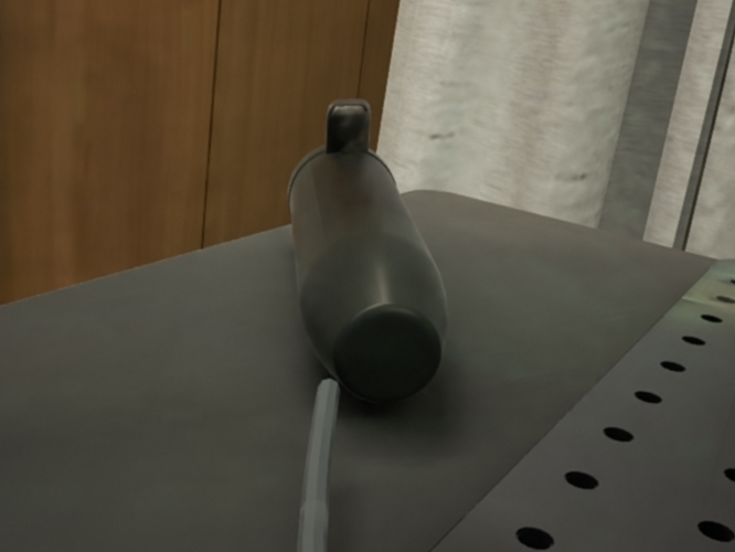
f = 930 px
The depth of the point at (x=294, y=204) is 31.4 cm.
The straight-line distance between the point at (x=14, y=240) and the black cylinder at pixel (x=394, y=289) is 125.0 cm.
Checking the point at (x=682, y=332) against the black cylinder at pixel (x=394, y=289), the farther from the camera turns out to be the point at (x=682, y=332).
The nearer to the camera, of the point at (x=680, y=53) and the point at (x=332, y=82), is the point at (x=680, y=53).
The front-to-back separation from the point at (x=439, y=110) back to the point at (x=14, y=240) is 52.3 cm.
